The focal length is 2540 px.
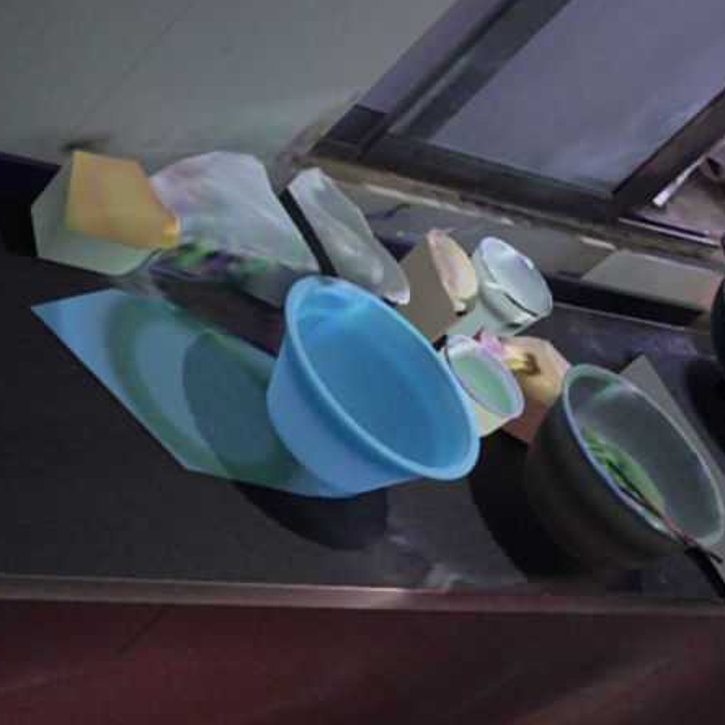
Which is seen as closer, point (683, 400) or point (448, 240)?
point (448, 240)

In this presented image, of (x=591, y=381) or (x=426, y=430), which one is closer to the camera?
(x=426, y=430)

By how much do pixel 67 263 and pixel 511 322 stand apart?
0.728 metres

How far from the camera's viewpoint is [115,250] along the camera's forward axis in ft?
9.423

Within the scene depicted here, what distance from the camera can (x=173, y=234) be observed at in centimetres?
293.1

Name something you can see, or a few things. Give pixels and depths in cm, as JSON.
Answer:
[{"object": "blue basin", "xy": [374, 395], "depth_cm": 306.2}, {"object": "yellow packet", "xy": [134, 227], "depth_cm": 286.8}, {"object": "pale bag", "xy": [235, 239], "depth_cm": 301.3}]

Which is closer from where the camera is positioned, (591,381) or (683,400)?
(591,381)

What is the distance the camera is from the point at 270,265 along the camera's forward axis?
3.070 meters

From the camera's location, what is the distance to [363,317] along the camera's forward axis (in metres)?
3.045

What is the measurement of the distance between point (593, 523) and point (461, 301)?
0.331 m

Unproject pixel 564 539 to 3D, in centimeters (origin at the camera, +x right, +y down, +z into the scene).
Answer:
(25.4, 22.4, 320.3)

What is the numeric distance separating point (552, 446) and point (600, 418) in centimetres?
19.1

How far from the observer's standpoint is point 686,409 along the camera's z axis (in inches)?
139.08

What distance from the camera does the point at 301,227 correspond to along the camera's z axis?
3.110m

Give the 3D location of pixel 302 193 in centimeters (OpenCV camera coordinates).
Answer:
(-7.3, -20.7, 311.2)

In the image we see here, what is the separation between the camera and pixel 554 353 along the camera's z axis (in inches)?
132.48

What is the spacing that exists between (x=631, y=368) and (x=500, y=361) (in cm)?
39.4

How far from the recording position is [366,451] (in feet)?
9.342
